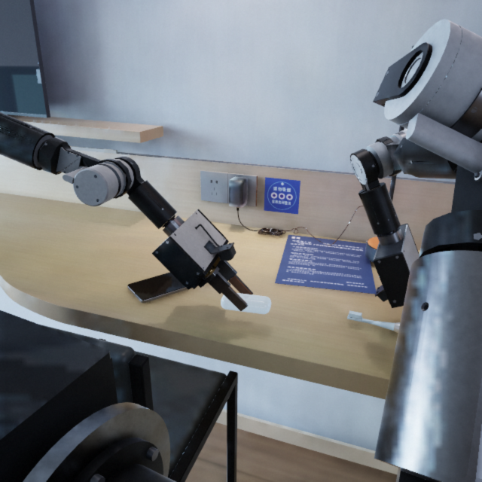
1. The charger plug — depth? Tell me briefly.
The distance between the lens and the charger plug is 112.9 cm.
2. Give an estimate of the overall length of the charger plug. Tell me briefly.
The longest side of the charger plug is approximately 9.3 cm.
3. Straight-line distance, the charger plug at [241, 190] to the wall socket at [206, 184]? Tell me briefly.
The charger plug at [241, 190] and the wall socket at [206, 184] are 12.9 cm apart.
